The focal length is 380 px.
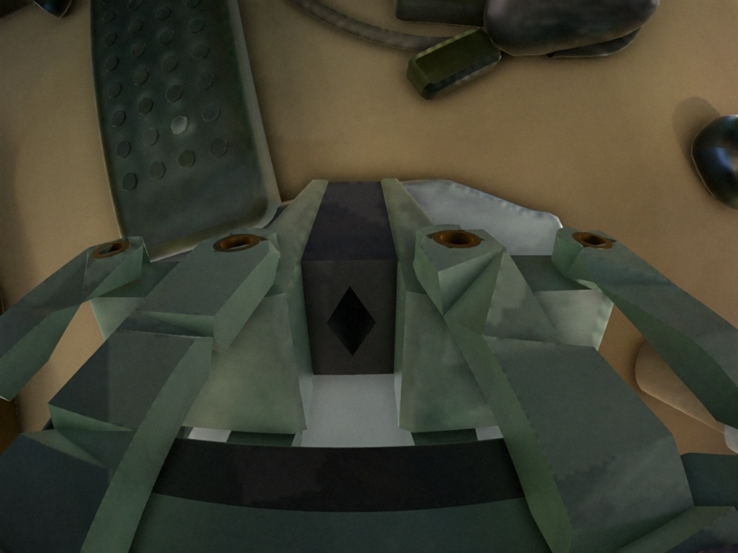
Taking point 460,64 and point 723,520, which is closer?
point 723,520

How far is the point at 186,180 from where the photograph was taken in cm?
8.5

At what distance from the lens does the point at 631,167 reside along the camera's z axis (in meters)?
0.108

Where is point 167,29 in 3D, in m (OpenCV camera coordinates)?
(-0.056, -0.069, 0.081)

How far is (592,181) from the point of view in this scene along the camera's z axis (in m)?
0.108

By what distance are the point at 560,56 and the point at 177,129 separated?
11.8cm

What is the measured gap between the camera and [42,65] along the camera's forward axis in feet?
0.328

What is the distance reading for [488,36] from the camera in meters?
0.096

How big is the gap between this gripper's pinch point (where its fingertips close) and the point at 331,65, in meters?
0.051

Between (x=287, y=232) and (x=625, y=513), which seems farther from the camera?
(x=287, y=232)

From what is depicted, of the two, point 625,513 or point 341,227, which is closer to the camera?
point 625,513

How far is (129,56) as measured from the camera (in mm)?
82

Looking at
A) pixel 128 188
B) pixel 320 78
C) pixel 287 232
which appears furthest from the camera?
pixel 320 78

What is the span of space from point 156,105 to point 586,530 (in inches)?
4.39

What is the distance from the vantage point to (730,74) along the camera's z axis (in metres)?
0.106

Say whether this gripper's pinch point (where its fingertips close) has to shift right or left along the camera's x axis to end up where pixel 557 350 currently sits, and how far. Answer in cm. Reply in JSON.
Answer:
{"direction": "right", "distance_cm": 1.7}

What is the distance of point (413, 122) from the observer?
0.348 ft

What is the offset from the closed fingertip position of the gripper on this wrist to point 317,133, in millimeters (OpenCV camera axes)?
(-11, -27, 5)

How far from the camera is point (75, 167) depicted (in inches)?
4.10

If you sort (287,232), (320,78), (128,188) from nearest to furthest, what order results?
1. (287,232)
2. (128,188)
3. (320,78)

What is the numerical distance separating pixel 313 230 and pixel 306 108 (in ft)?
0.193

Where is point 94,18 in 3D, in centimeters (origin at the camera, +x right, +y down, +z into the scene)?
(-8.7, -8.2, 8.0)

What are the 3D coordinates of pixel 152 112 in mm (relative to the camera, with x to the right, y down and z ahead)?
(-57, -43, 83)

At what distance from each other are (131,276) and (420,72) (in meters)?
0.089

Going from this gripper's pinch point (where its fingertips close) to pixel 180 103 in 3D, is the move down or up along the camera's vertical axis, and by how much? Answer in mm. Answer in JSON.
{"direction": "up", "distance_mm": 30}

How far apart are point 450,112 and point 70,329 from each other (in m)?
0.148
